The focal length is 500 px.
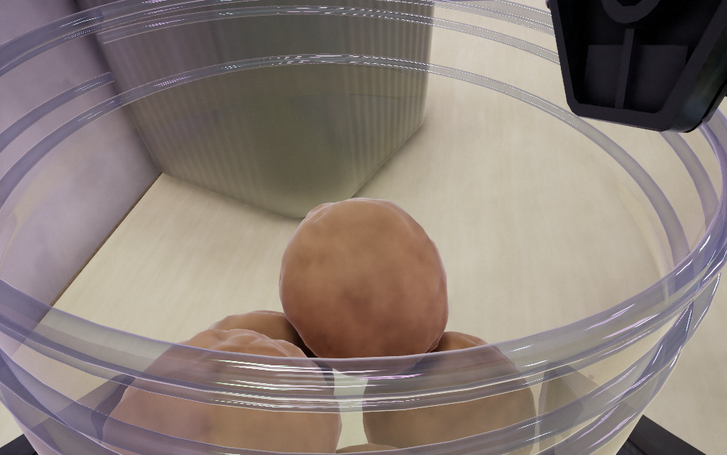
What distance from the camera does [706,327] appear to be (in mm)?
236

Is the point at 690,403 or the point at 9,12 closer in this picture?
the point at 690,403

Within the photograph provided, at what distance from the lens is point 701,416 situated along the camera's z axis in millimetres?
205

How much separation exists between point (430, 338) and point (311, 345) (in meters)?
0.02

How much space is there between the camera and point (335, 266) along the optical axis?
9.0cm

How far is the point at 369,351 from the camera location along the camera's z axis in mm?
90

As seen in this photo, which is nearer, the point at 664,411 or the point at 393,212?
the point at 393,212

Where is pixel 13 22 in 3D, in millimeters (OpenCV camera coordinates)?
(-176, -103, 251)

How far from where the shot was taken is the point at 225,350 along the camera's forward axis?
66 millimetres

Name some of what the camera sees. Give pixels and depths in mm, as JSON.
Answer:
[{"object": "brown ball", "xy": [383, 308], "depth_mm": 88}]

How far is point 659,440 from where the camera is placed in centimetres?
6.9

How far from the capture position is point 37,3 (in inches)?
10.38

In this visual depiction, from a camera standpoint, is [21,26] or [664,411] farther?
[21,26]

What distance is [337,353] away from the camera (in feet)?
0.30

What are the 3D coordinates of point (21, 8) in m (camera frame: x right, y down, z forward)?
(-0.175, -0.112, 0.255)

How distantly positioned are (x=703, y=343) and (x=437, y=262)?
0.20 m

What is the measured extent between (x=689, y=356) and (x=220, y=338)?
0.23 m

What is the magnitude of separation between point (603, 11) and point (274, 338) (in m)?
0.08
